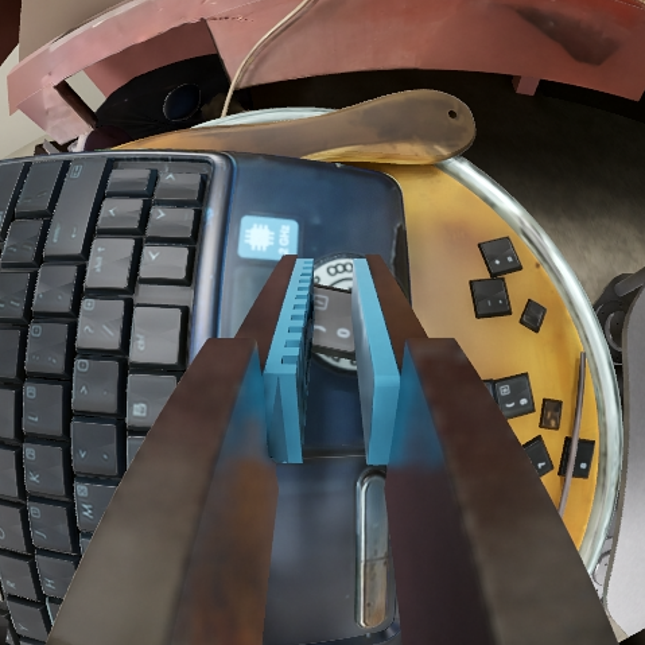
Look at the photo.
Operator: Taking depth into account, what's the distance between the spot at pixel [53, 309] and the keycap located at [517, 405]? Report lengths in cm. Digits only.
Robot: 17.7
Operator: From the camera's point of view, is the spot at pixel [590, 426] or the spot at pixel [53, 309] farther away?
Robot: spot at pixel [590, 426]
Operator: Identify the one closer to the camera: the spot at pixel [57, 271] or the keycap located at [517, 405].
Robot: spot at pixel [57, 271]
